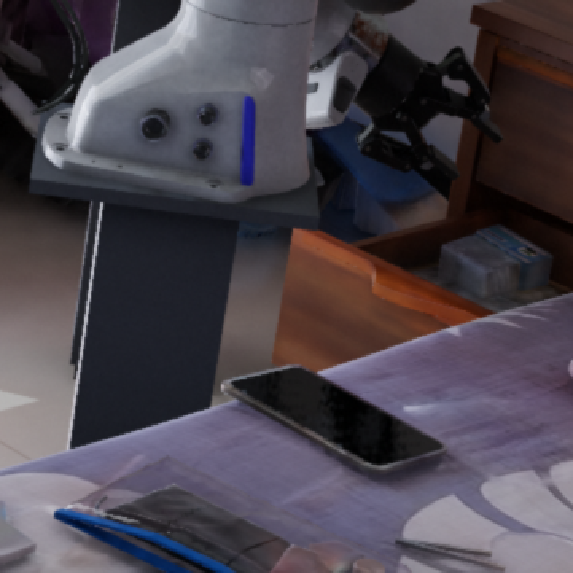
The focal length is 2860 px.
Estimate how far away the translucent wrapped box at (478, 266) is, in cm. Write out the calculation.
Real span: about 9.4 cm
Endpoints: (441, 247), (518, 286)
Span in the image = sqrt((518 - 441)^2 + (286 - 247)^2) = 86 px
Depth = focal length * real span / span in the image = 2860 * 9.4 / 86 = 312.6 cm
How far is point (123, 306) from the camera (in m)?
2.387
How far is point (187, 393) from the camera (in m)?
2.420
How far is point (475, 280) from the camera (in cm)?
303.6
